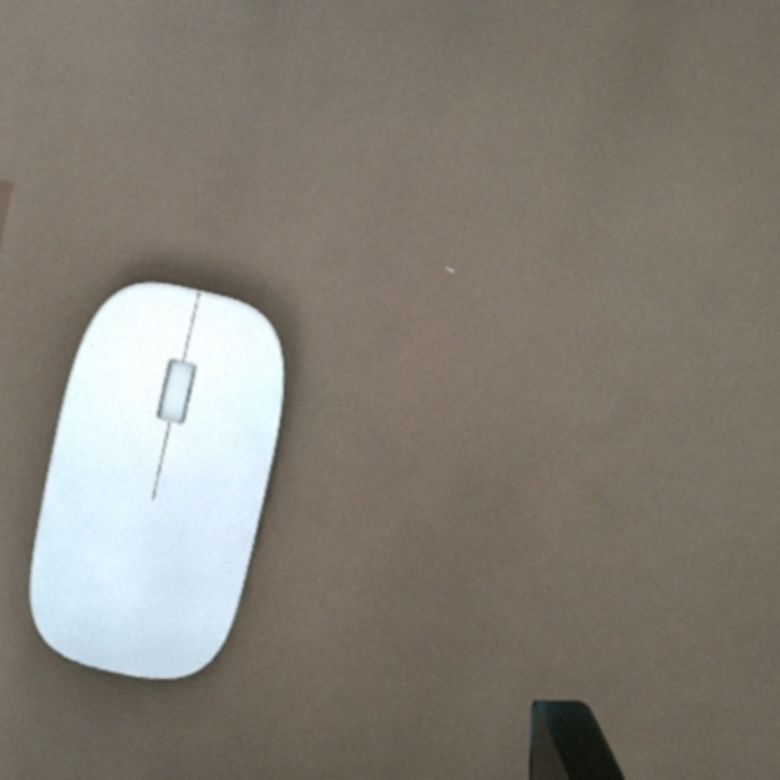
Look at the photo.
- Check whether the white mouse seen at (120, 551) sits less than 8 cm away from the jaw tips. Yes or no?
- No.
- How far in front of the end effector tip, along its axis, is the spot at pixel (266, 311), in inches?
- Approximately 6.0 in.
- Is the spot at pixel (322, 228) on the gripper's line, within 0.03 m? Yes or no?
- No.
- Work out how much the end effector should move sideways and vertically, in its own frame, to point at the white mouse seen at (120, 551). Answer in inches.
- Left 1.4 in, then down 0.7 in.
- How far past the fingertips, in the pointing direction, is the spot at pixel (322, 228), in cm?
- Approximately 15.2 cm.
